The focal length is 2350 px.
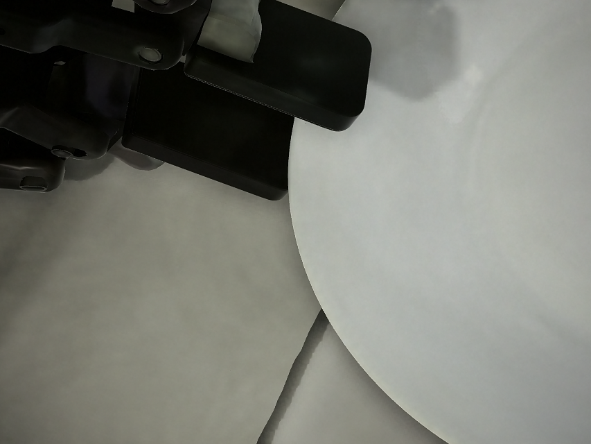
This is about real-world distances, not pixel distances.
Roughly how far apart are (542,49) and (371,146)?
50mm

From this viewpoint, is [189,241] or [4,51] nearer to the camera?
[4,51]

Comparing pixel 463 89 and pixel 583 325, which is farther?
pixel 463 89

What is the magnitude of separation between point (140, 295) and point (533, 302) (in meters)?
0.085

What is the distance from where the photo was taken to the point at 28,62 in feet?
1.643

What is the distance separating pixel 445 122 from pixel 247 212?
0.048 metres

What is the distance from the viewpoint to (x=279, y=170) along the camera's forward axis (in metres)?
0.504

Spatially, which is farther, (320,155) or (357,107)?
(320,155)

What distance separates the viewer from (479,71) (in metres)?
0.528

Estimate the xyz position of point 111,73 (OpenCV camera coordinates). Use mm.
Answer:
(-39, -31, 499)

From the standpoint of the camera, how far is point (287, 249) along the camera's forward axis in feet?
1.681

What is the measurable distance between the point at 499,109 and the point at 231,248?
0.068 m

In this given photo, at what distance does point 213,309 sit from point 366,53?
66mm

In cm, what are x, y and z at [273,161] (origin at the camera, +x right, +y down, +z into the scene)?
(-0.5, -1.3, 50.4)

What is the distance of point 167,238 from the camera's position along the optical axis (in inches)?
20.40

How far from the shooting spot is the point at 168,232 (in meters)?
0.519

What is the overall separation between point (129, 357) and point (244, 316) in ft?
0.086

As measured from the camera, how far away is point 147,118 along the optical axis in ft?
1.624

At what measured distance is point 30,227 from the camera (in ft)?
1.717

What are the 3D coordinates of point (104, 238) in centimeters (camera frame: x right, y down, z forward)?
(-4.2, 0.4, 52.0)

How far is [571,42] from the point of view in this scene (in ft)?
1.746
